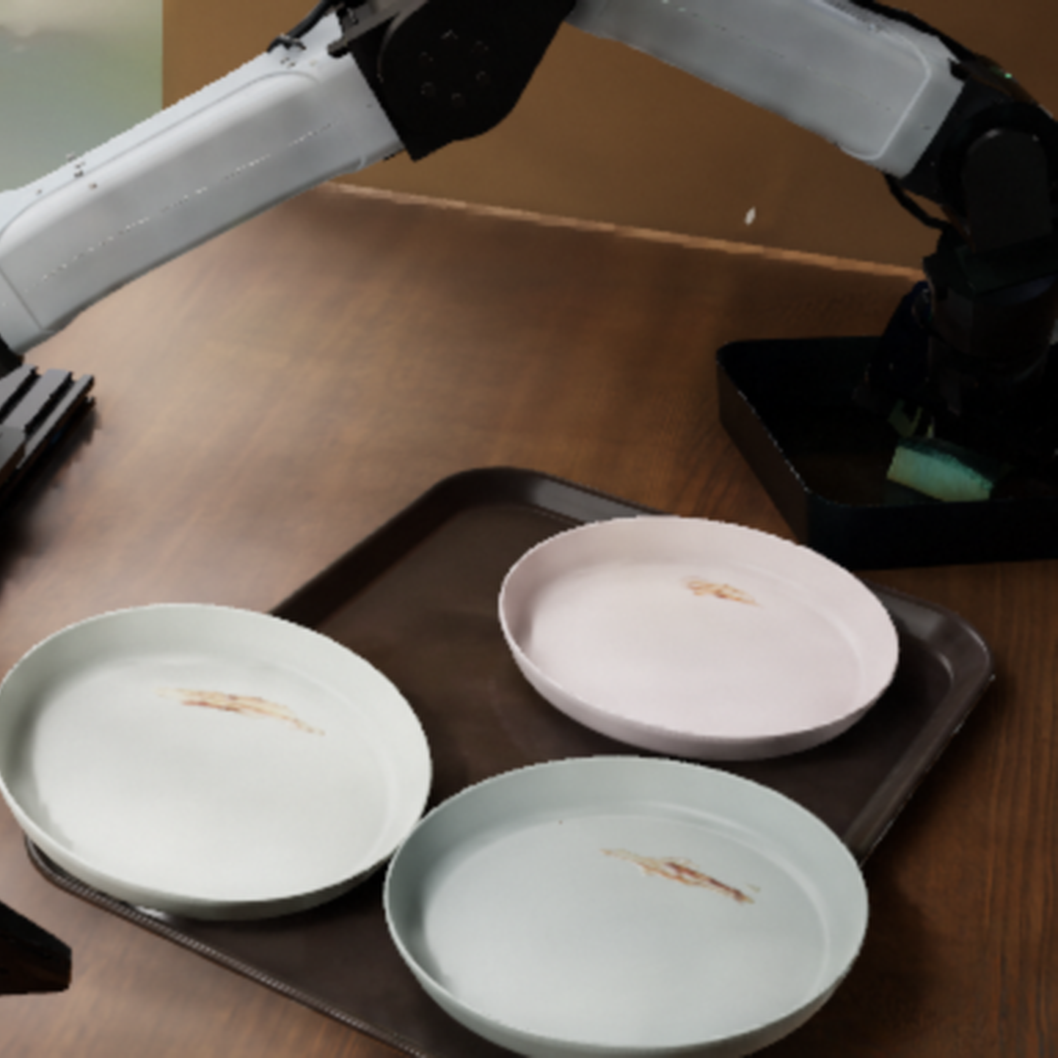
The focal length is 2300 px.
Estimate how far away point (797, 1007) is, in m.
0.819
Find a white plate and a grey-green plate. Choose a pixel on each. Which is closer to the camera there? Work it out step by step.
White plate: pixel (651, 596), depth ≈ 111.9 cm
Grey-green plate: pixel (745, 943), depth ≈ 88.4 cm
Depths: 88.4 < 111.9
Answer: grey-green plate
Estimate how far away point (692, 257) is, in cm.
148.9
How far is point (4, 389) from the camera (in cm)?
124.1
